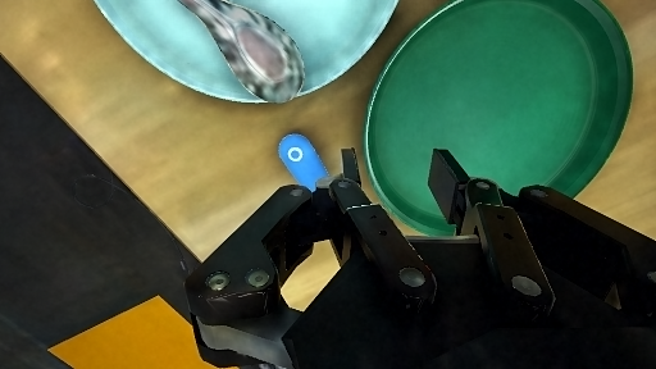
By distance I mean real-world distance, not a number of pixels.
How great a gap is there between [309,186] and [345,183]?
0.120 m

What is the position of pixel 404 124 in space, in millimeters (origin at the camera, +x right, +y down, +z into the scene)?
(57, -44, 241)

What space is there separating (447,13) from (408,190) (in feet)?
0.421

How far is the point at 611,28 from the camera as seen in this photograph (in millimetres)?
203

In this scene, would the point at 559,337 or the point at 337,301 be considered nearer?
the point at 559,337

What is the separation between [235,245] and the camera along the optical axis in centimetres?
9.3

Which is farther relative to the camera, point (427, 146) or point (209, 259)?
point (427, 146)

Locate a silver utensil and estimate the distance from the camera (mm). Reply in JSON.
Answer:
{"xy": [281, 59], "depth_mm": 205}

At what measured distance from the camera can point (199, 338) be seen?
0.287ft

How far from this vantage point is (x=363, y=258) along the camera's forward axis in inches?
3.78

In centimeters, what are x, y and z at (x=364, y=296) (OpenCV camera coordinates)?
(0.9, 2.7, 8.0)

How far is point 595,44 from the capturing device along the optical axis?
218 mm

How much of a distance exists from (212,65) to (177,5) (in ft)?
0.127

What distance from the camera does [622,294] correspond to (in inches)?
3.37

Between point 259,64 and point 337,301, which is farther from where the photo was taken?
point 259,64

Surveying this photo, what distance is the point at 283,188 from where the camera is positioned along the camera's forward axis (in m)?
0.122

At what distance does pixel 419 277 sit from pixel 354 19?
185 mm

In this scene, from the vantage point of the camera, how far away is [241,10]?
0.194 m
